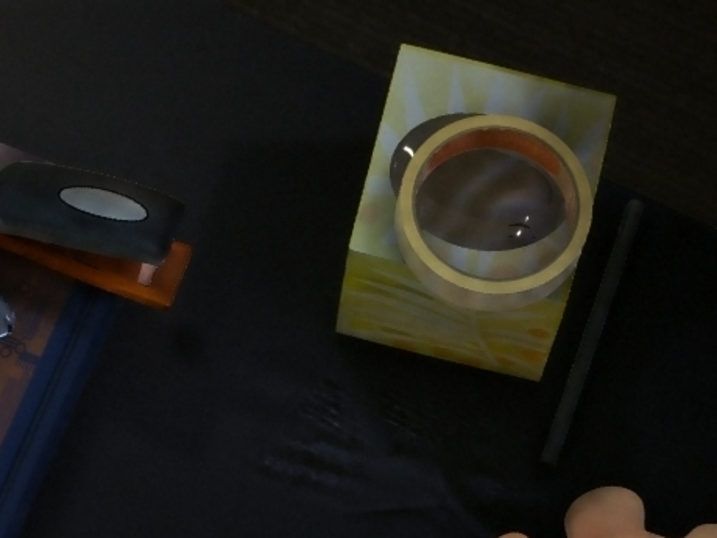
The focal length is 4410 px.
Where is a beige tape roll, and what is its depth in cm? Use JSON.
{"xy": [445, 284], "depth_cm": 212.8}
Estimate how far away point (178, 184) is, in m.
2.301
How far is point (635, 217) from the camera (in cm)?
228.9
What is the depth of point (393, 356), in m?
2.275
